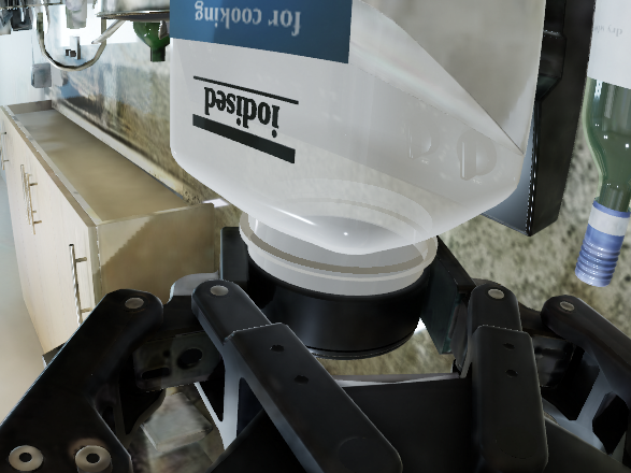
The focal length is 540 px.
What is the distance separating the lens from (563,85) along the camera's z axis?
0.468 metres

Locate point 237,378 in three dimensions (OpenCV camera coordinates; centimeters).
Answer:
(-1.4, 2.6, 9.6)

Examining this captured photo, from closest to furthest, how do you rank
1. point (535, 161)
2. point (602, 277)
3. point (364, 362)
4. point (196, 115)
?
1. point (196, 115)
2. point (602, 277)
3. point (535, 161)
4. point (364, 362)

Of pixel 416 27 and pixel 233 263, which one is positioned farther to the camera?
pixel 233 263

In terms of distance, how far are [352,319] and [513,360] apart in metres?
0.050

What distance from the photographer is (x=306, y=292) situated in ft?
0.443

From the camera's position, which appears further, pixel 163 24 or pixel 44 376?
pixel 163 24

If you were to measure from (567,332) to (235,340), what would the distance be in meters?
0.079

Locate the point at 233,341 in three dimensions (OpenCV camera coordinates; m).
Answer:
(-0.014, 0.019, 0.095)

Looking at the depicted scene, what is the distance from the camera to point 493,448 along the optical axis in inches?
2.92

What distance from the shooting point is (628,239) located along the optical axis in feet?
1.641

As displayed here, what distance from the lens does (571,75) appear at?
47.2 cm

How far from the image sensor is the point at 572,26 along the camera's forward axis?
446 millimetres

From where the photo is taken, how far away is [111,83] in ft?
5.315

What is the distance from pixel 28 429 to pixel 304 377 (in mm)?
45

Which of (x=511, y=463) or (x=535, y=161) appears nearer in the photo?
(x=511, y=463)

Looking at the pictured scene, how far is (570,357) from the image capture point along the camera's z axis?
0.412 feet

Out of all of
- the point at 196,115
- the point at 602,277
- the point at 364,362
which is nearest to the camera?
the point at 196,115

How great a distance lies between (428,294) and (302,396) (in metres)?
0.083

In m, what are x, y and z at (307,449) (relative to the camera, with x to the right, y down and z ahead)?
(0.000, 0.030, 0.073)

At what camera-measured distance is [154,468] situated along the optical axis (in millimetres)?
804

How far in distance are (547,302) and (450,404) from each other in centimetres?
5.0

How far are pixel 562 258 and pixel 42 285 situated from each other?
70.43 inches
